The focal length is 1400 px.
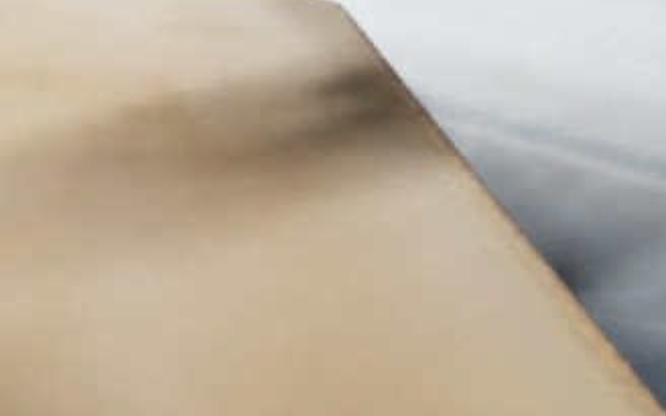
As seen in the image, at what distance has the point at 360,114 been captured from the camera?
205 millimetres

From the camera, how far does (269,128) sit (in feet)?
0.645

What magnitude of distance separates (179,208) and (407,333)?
0.040m

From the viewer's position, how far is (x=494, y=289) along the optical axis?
0.493ft

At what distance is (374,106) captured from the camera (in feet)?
0.686

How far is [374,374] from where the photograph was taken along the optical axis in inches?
5.15

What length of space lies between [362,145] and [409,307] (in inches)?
2.01

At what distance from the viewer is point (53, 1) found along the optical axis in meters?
0.259

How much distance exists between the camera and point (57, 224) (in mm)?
160

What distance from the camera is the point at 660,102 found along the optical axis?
0.936ft

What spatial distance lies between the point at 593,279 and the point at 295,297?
0.225ft

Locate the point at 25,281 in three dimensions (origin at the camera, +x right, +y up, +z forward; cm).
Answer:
(-3.2, -0.8, 14.5)

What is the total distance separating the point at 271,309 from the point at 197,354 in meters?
0.012

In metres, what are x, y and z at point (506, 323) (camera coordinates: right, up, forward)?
(0.018, -0.012, 0.143)

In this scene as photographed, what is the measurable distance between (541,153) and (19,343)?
0.138 m

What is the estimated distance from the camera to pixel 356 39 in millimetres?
245

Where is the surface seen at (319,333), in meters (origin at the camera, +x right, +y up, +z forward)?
(-0.001, -0.012, 0.138)

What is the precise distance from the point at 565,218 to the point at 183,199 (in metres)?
0.076
